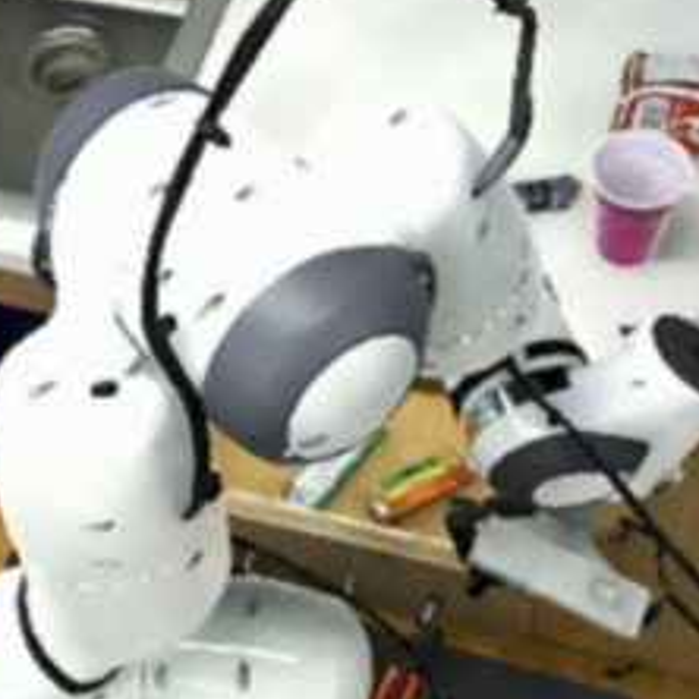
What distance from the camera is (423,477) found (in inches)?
55.54

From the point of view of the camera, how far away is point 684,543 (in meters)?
1.63

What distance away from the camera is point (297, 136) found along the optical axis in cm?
148.5

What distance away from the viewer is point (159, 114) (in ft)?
2.05

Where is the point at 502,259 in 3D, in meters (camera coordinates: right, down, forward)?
(0.075, -0.044, 0.696)

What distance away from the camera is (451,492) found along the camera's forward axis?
142.2 centimetres

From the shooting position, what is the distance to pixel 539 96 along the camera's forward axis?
1.50m

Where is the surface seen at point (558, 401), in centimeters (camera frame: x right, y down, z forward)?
(13.6, 3.4, 92.8)

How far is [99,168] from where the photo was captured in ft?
2.03

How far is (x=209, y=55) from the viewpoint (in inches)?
61.16

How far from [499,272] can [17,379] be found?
24.1 centimetres
